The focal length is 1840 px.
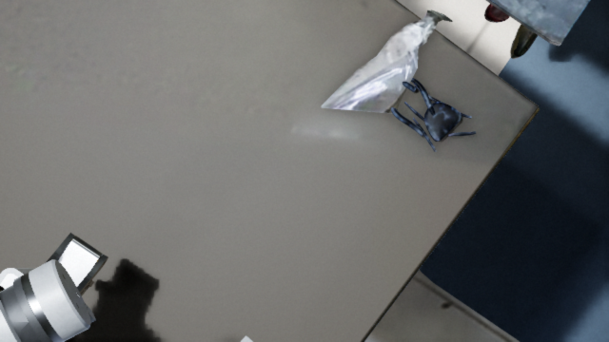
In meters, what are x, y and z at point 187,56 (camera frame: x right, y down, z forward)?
(-0.094, -0.093, 1.485)

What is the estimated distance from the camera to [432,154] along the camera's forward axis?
1468 mm

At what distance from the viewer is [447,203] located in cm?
146.6

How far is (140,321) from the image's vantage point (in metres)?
1.482

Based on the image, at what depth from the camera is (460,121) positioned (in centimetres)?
146.7

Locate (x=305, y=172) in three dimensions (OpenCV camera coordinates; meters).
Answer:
(0.001, 0.001, 1.475)

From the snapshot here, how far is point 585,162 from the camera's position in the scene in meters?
2.162

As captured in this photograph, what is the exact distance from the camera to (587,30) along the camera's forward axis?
7.106 feet

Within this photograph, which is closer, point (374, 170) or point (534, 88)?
point (374, 170)

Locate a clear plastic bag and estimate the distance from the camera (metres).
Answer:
(375, 76), 1.461 metres

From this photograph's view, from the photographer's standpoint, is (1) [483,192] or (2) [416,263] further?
(1) [483,192]

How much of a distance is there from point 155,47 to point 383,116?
0.193 metres

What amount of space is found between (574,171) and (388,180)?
73.6 cm

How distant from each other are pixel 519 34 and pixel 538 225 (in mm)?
580

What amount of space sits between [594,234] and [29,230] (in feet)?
2.869

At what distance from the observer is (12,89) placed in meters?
1.494

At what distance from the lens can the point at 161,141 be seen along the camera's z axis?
4.870 ft
